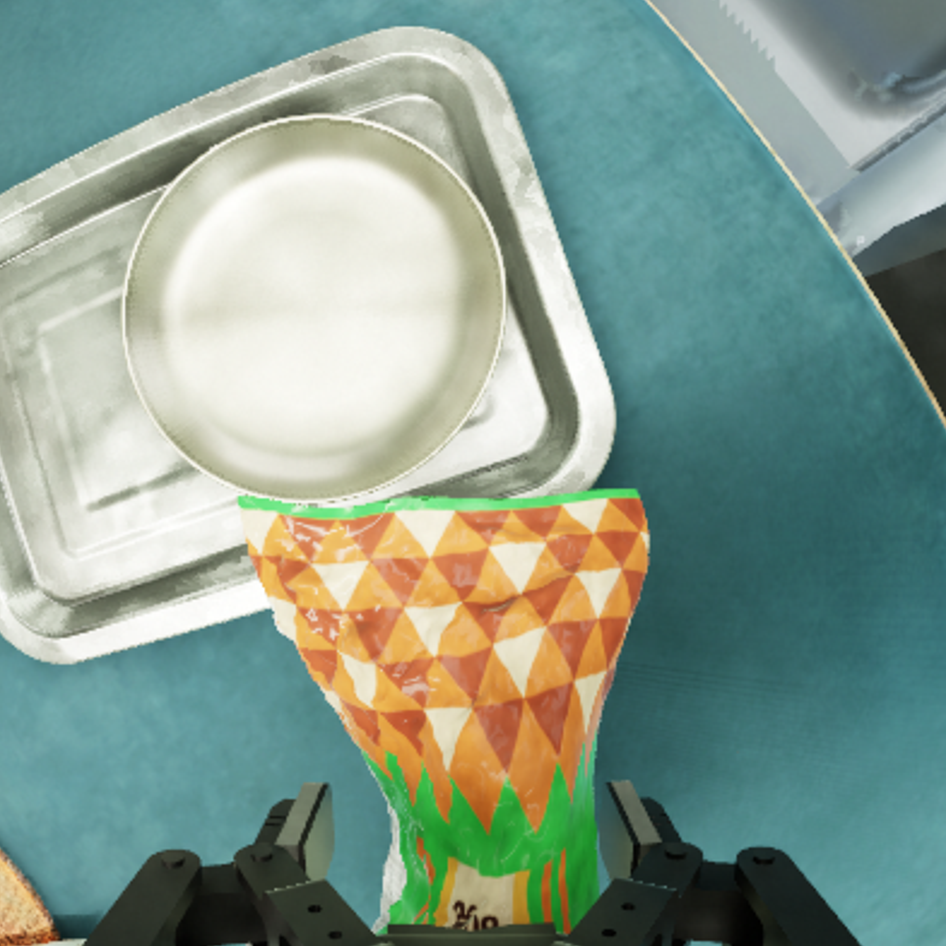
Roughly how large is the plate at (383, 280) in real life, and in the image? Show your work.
True size ≈ 13.8 cm
Edge pixels: (173, 449), (454, 168)
Size in the image = √((454 - 173)² + (449 - 168)²) = 397 px
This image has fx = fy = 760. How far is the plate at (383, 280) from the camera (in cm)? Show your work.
Depth = focal length × true size / size in the image = 760 × 13.8 / 397 = 26.4 cm
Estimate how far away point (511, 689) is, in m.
0.144
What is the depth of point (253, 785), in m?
0.280
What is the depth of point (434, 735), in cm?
14.6
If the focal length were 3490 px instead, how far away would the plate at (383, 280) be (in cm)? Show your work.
Depth = focal length × true size / size in the image = 3490 × 13.8 / 397 = 121.3 cm
